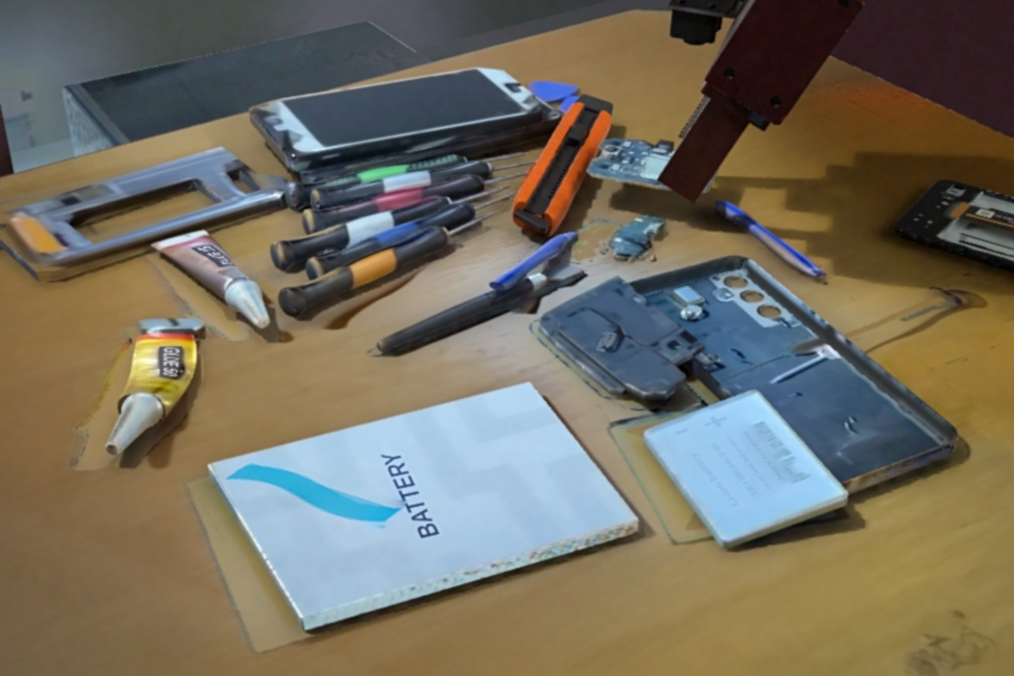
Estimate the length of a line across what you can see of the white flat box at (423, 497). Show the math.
True size ≈ 13.5 cm
Endpoints: (253, 548), (584, 450)
Apparent size = sqrt((584 - 253)^2 + (548 - 450)^2) = 345 px
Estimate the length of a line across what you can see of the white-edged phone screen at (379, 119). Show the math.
True size ≈ 16.3 cm
Endpoints: (264, 139), (533, 94)
Apparent size = sqrt((533 - 264)^2 + (139 - 94)^2) = 273 px
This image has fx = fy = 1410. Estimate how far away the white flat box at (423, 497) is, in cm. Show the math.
Distance from the camera = focal length * true size / apparent size = 1410 * 13.5 / 345 = 55.2 cm
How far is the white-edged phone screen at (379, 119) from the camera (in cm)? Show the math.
Distance from the camera = focal length * true size / apparent size = 1410 * 16.3 / 273 = 84.2 cm
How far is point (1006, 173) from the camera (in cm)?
83.0
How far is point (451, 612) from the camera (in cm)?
50.4
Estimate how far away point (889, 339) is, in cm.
66.9
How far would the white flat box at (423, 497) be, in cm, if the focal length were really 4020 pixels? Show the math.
Distance from the camera = focal length * true size / apparent size = 4020 * 13.5 / 345 = 157.3 cm
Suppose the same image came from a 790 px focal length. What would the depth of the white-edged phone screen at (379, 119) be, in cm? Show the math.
Distance from the camera = focal length * true size / apparent size = 790 * 16.3 / 273 = 47.2 cm
